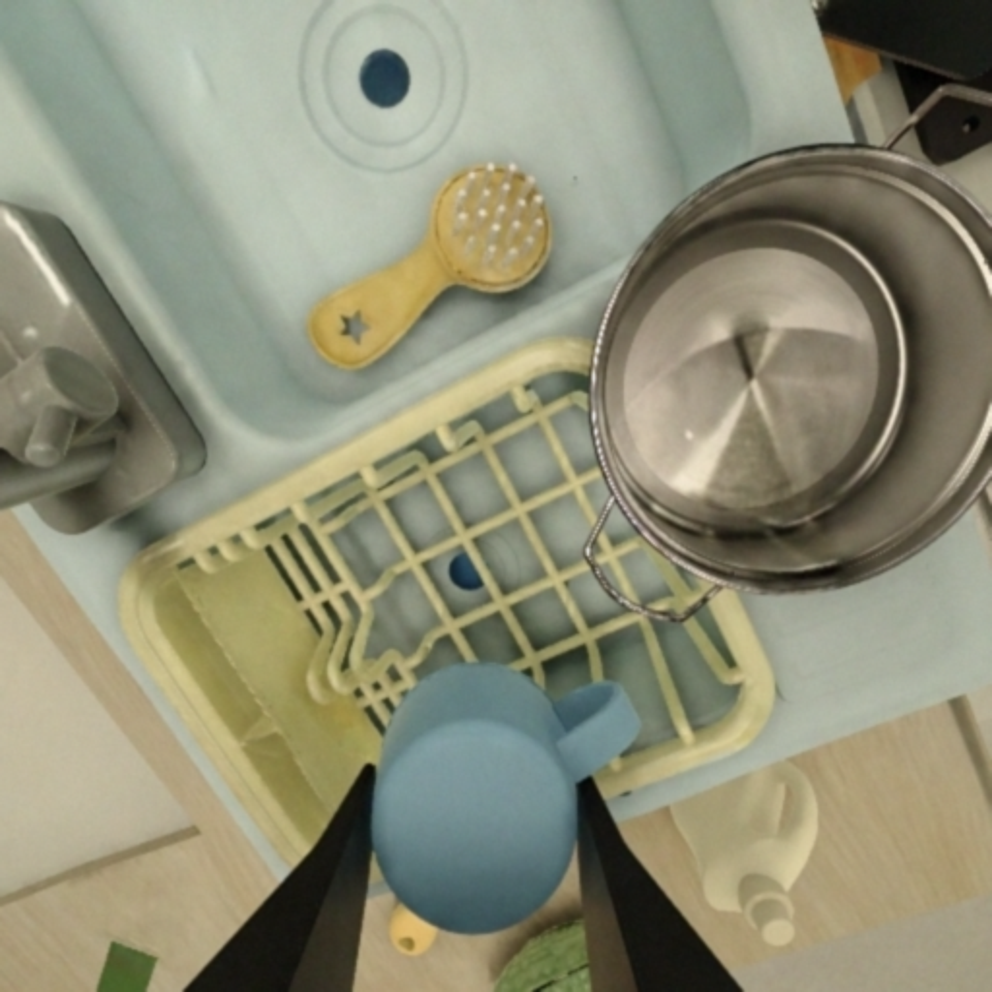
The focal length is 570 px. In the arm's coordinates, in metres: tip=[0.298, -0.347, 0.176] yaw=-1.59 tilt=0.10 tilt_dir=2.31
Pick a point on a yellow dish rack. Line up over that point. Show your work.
Yellow dish rack: at (206, 663)
Where the gripper would land: (503, 605)
Gap right in the image ~ -0.100 m
Gap up in the image ~ 0.005 m (measured parallel to the ground, though from here the point appears below the landing spot)
Image right, in the arm's axes = (cos(yaw), sin(yaw)) = (cos(-1.59), sin(-1.59)) = (-0.019, -1.000)
Image up, in the arm's axes = (-sin(yaw), cos(yaw)) = (1.000, -0.019)
Move = gap right * image right + gap up * image up = -0.100 * (-0.019, -1.000) + 0.005 * (1.000, -0.019) = (0.007, 0.100) m
Goal = tip + move = (0.298, -0.347) + (0.007, 0.100) = (0.305, -0.247) m
Distance to move = sqrt(0.007**2 + 0.100**2) = 0.100 m
Lined up before the move (within 0.02 m)? 0.100 >= 0.02, so no
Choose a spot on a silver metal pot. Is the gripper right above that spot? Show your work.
Silver metal pot: at (853, 272)
Where the gripper would land: (503, 605)
Gap right in the image ~ 0.096 m
Gap up in the image ~ 0.131 m
Image right, in the arm's axes = (cos(yaw), sin(yaw)) = (cos(-1.59), sin(-1.59)) = (-0.019, -1.000)
Image up, in the arm's axes = (-sin(yaw), cos(yaw)) = (1.000, -0.019)
Move = gap right * image right + gap up * image up = 0.096 * (-0.019, -1.000) + 0.131 * (1.000, -0.019) = (0.129, -0.098) m
Goal = tip + move = (0.298, -0.347) + (0.129, -0.098) = (0.427, -0.445) m
Distance to move = sqrt(0.129**2 + (-0.098)**2) = 0.162 m
Lined up (within 0.02 m)? 0.162 >= 0.02, so no
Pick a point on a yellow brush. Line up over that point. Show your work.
Yellow brush: at (483, 248)
Where the gripper would land: (503, 605)
Gap right in the image ~ -0.006 m
Gap up in the image ~ 0.144 m
Image right, in the arm's axes = (cos(yaw), sin(yaw)) = (cos(-1.59), sin(-1.59)) = (-0.019, -1.000)
Image up, in the arm's axes = (-sin(yaw), cos(yaw)) = (1.000, -0.019)
Move = gap right * image right + gap up * image up = -0.006 * (-0.019, -1.000) + 0.144 * (1.000, -0.019) = (0.144, 0.003) m
Goal = tip + move = (0.298, -0.347) + (0.144, 0.003) = (0.442, -0.344) m
Distance to move = sqrt(0.144**2 + 0.003**2) = 0.144 m
Lined up before the move (within 0.02 m)? 0.144 >= 0.02, so no
